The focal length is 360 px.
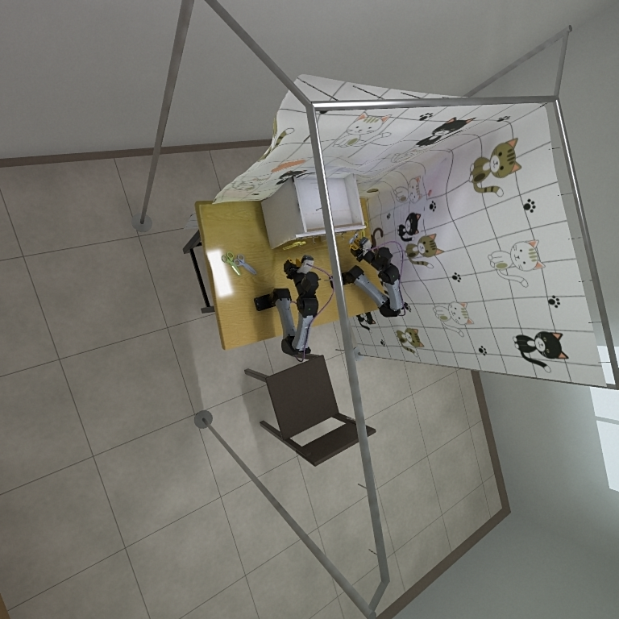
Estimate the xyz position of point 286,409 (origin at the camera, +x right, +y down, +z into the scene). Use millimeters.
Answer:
(-140, 612, 2206)

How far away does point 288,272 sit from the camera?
1.562m

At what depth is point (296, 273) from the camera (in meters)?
1.561

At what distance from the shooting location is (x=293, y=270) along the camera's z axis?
1.539m

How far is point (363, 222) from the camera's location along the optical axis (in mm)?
1676

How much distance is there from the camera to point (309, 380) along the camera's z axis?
2.286m

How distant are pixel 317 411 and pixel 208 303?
97.5 centimetres

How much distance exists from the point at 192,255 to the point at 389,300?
48.42 inches

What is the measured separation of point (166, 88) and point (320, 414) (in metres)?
1.902

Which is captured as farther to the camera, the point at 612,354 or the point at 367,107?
the point at 612,354

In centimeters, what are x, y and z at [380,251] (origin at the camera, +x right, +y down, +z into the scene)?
(32.7, -27.1, 167.5)

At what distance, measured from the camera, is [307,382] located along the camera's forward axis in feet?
7.474

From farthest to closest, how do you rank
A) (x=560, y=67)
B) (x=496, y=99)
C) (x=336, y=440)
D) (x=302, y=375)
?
(x=302, y=375), (x=336, y=440), (x=560, y=67), (x=496, y=99)

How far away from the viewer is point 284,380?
2205 millimetres

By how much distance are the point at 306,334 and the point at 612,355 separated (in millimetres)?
1143

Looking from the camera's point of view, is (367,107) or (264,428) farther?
(264,428)

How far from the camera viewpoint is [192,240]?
2080 mm
